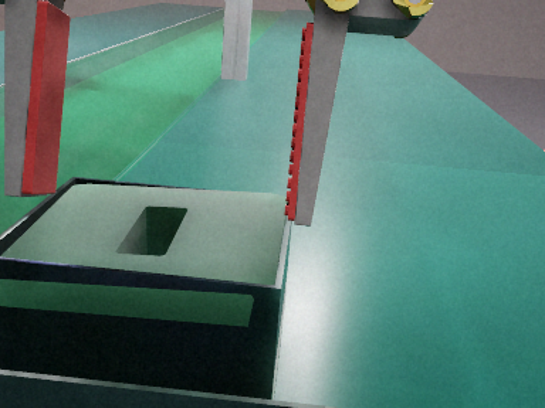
Query: In this picture, how far from the camera is pixel (x=334, y=132), in centimeters?
Result: roughly 86.8 centimeters
Query: pixel (x=128, y=333) or pixel (x=366, y=19) nearer to camera
Result: pixel (x=366, y=19)
Query: In the actual world, the dark box near (x=65, y=349) is how far from pixel (x=75, y=326), in centimeters?
Result: roughly 1.0 centimeters
